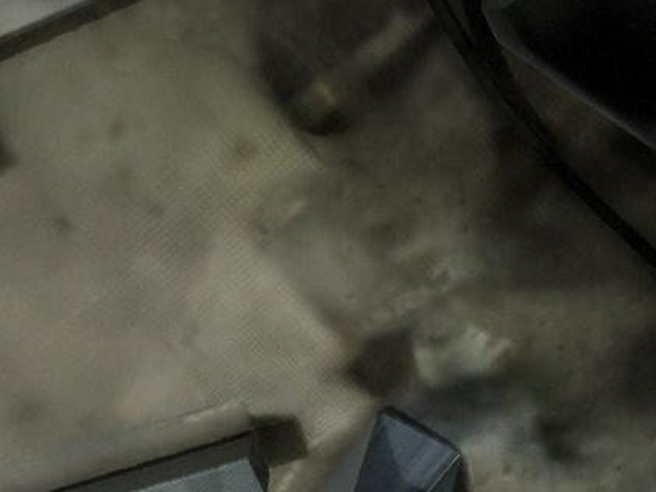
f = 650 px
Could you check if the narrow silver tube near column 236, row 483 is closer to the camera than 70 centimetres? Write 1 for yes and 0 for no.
1
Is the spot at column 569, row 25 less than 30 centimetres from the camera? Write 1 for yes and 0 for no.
1
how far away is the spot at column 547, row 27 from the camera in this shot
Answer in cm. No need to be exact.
approximately 20 centimetres
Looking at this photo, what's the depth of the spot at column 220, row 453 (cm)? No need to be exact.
approximately 30 centimetres
